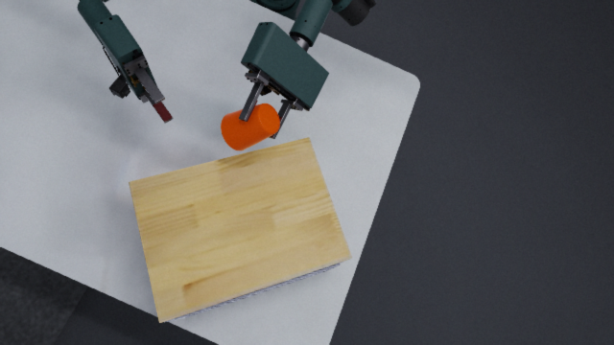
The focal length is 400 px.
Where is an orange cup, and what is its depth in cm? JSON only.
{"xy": [262, 125], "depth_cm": 65.3}
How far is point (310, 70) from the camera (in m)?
0.701
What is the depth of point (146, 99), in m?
0.771
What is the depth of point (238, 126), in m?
0.672
